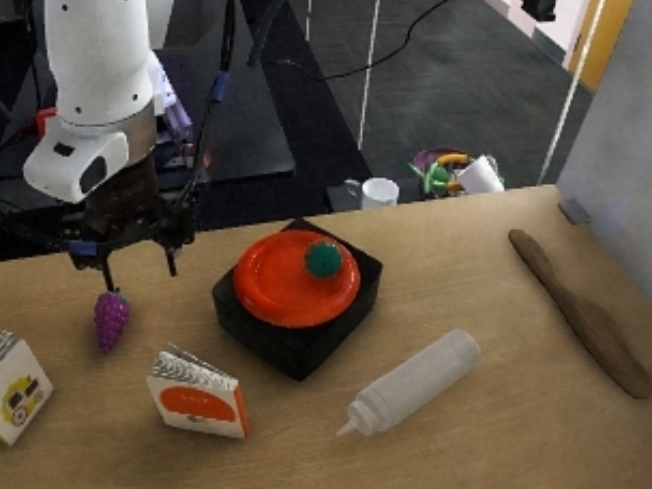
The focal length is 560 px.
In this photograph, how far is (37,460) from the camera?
538 mm

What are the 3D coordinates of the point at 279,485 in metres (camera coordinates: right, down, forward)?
(-0.056, 0.245, 0.540)

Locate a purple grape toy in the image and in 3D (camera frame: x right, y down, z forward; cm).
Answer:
[112,314], at (-25.9, 8.4, 64.1)

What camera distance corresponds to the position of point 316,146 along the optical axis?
2.306 m

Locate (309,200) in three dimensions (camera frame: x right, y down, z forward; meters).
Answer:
(-0.060, -0.160, 2.061)

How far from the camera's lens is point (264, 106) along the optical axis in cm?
114.9

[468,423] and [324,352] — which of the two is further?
[324,352]

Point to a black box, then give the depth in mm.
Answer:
(286, 346), 587 mm

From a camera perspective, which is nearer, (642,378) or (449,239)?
(642,378)

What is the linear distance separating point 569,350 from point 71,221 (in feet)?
1.977

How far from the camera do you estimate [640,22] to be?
2.203 ft

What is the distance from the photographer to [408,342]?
67.5cm

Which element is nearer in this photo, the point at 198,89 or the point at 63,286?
the point at 63,286

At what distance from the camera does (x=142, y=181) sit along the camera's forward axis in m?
0.498

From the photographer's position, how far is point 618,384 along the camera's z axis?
24.32 inches

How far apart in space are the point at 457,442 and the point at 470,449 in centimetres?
1.6

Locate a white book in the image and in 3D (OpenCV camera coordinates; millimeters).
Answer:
(5, 410), at (-355, 178, 527)

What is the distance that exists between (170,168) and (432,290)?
521 mm

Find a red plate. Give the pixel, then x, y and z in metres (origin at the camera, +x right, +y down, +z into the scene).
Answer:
(256, 284), at (-0.081, 0.045, 0.642)

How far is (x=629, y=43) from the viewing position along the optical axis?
0.701 m

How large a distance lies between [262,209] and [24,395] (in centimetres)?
149.6
